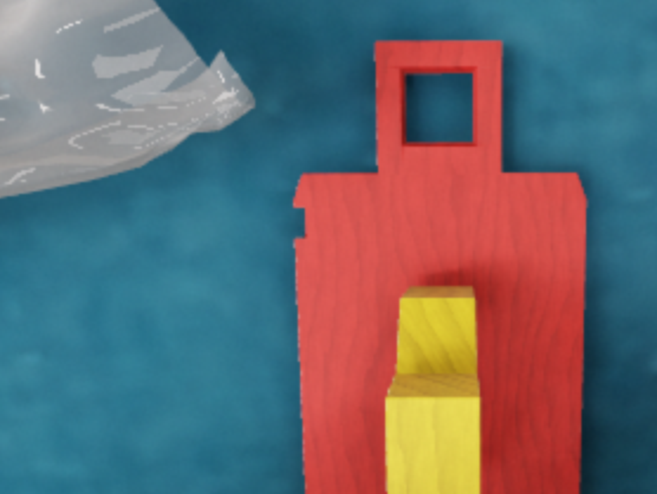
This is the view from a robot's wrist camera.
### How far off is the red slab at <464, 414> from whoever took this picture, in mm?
120 mm

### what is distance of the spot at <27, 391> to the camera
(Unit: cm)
20.8 cm

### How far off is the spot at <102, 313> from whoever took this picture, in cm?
20.3 cm

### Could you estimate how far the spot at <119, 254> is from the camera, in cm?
20.2 cm

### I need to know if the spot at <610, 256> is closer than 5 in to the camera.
no

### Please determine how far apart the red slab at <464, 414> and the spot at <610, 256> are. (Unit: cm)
8.1 cm

